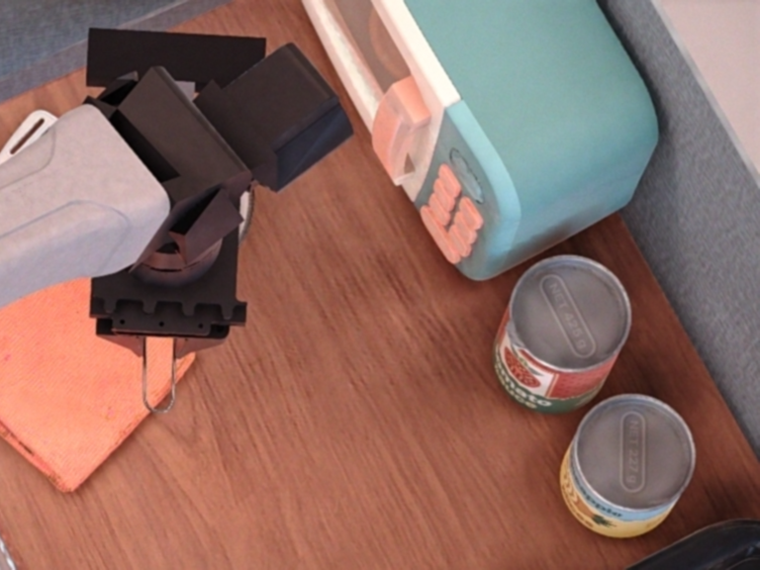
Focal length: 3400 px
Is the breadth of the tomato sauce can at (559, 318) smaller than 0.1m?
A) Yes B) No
A
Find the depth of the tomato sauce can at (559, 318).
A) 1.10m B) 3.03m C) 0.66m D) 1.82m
D
